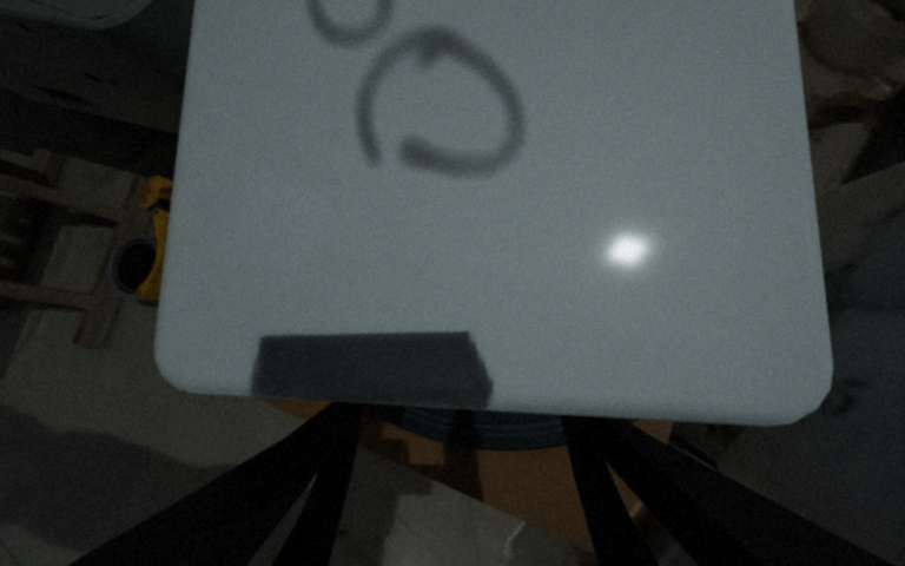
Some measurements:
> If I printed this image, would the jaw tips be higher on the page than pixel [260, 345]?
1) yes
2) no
2)
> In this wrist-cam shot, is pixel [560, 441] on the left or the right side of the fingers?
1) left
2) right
2)
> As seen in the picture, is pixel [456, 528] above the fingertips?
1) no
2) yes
1)
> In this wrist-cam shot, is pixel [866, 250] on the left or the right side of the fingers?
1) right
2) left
1)
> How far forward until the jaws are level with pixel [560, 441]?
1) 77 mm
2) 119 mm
1)
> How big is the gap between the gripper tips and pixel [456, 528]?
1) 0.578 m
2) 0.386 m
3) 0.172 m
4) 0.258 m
2)
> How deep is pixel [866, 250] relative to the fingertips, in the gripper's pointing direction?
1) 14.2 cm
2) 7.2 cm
1)
